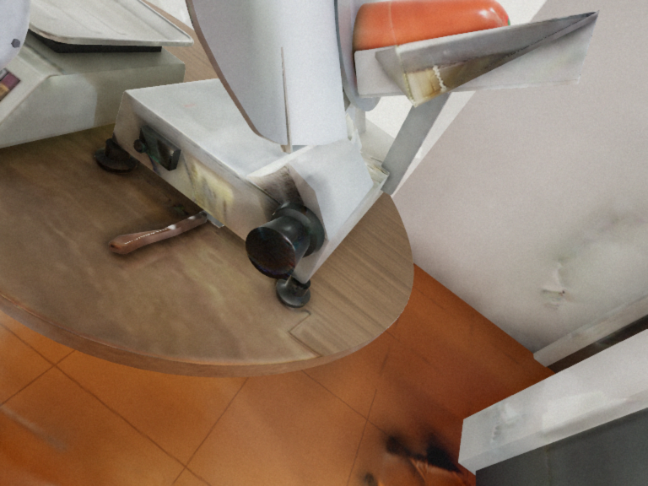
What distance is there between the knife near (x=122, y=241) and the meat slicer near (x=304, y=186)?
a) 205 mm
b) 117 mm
a
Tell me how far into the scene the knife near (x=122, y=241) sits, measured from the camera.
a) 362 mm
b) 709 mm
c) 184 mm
a
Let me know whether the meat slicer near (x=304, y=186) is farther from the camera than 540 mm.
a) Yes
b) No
b
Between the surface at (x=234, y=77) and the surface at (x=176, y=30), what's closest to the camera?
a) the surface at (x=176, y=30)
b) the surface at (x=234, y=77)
b
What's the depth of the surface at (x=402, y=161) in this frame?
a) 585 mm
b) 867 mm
a
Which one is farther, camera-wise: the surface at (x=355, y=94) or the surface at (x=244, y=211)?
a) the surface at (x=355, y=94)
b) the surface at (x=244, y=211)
a
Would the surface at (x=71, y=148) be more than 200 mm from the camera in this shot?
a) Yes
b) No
a
